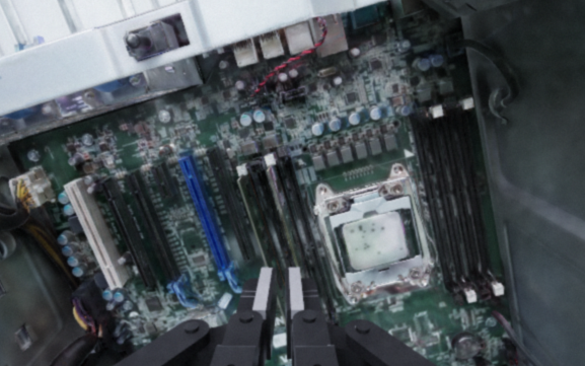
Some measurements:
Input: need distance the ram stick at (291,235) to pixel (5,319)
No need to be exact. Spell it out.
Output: Nineteen centimetres
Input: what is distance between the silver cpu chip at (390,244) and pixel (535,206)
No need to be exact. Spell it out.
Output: Ten centimetres
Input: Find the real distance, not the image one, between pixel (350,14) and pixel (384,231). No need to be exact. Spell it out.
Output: Fifteen centimetres
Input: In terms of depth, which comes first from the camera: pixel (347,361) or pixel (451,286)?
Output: Pixel (347,361)
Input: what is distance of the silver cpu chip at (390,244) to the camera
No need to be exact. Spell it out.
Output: Thirty centimetres
